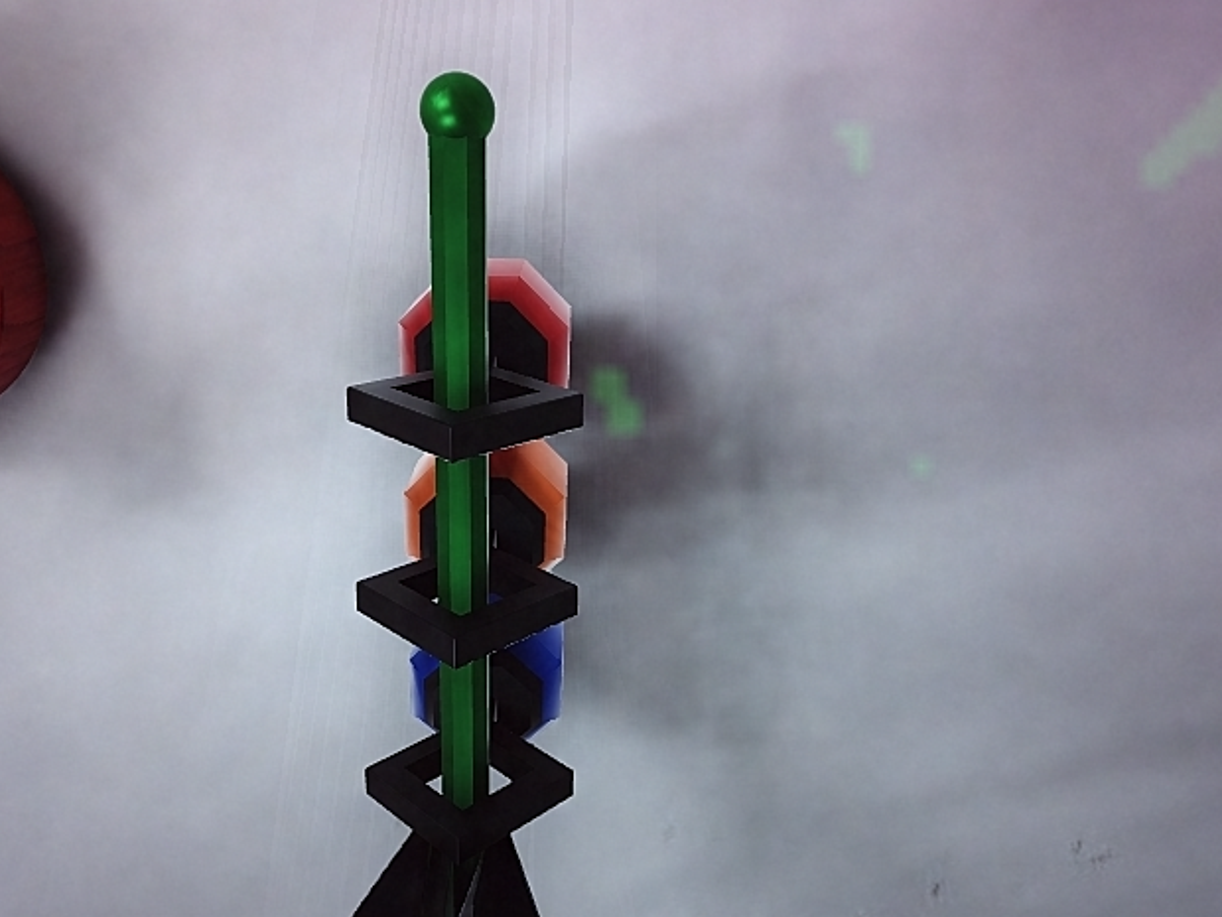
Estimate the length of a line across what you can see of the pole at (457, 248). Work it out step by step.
Physical size ≈ 2.4 cm
Edge pixels: (457, 70), (457, 409)
Size in the image = 409 − 70 = 339 px
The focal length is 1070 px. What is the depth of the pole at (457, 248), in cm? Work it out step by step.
Depth = focal length × physical size ÷ size in the image = 1070 × 2.4 ÷ 339 = 7.6 cm
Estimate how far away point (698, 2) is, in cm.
11.6
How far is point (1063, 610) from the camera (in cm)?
14.1
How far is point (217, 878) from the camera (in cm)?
15.0
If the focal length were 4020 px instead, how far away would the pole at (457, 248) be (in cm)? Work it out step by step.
Depth = focal length × physical size ÷ size in the image = 4020 × 2.4 ÷ 339 = 28.5 cm
